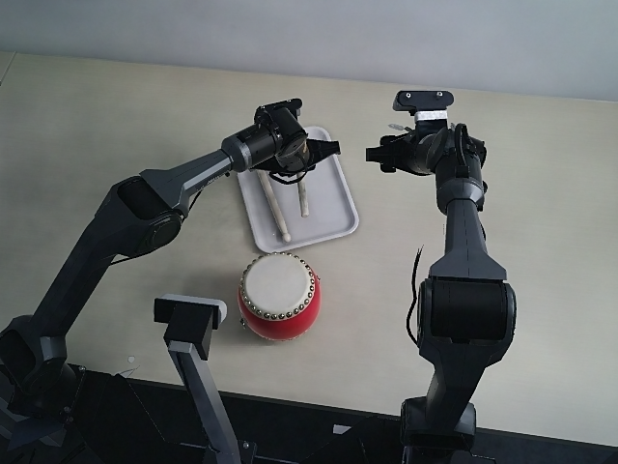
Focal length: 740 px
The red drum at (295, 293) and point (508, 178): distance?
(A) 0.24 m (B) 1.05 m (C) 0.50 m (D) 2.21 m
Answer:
C
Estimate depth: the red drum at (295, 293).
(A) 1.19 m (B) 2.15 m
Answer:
A
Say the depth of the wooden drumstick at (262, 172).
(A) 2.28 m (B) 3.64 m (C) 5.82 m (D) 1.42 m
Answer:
D
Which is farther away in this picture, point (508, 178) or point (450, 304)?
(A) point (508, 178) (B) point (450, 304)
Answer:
A
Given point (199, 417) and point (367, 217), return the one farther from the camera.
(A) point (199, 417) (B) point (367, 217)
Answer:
B
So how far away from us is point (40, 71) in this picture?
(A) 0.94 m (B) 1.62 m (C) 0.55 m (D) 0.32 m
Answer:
B
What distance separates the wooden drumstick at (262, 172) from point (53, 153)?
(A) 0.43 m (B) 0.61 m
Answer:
A
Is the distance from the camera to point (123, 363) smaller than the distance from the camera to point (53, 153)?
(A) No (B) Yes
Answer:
B
